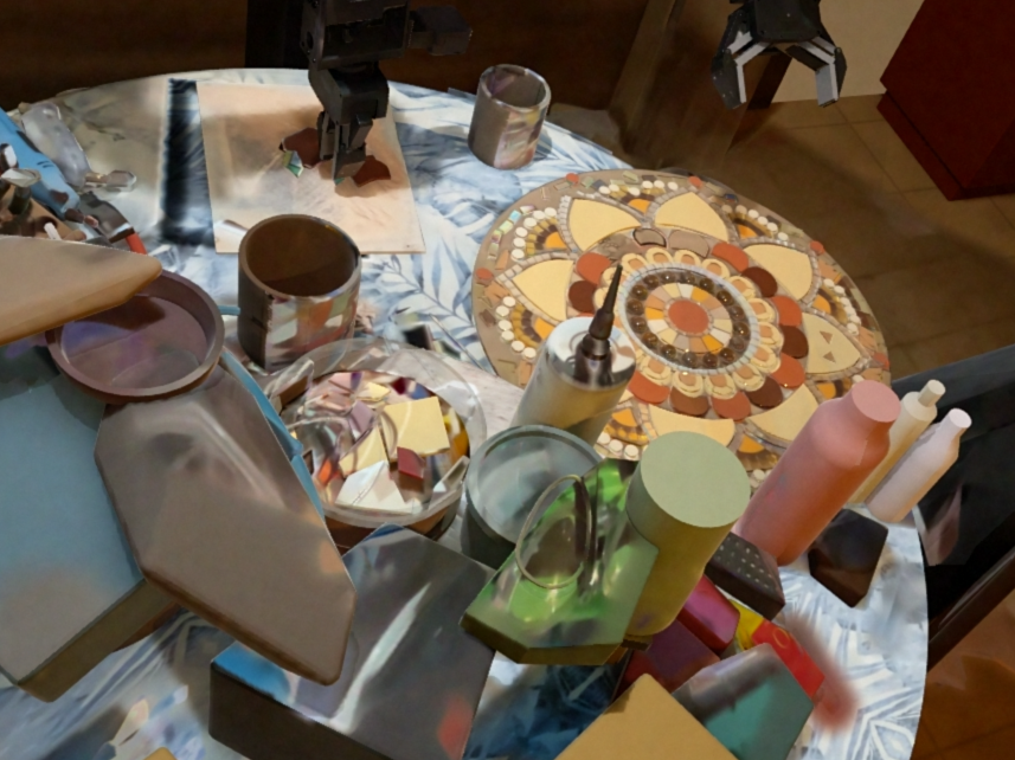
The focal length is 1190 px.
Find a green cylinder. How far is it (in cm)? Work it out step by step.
Pixel: (682, 494)
Endpoints: (625, 507), (708, 560)
Span in pixels = √((708 - 625)² + (560 - 507)²) = 98 px
True span ≈ 7.9 cm
Depth = focal length × true span / span in pixels = 1190 × 7.9 / 98 = 95.9 cm
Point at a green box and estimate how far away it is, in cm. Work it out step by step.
Pixel: (554, 588)
Endpoints: (523, 526), (638, 601)
Span in pixels = √((638 - 523)² + (601 - 526)²) = 137 px
True span ≈ 10.2 cm
Depth = focal length × true span / span in pixels = 1190 × 10.2 / 137 = 88.6 cm
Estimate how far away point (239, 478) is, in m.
0.798
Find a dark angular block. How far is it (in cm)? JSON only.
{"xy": [845, 538], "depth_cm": 118.8}
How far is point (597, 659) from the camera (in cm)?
88.1
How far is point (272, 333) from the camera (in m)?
1.116
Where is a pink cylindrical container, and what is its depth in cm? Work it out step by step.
Pixel: (814, 482)
Endpoints: (790, 443), (855, 493)
Span in pixels = √((855 - 790)² + (493 - 443)²) = 82 px
True span ≈ 7.2 cm
Depth = focal length × true span / span in pixels = 1190 × 7.2 / 82 = 104.5 cm
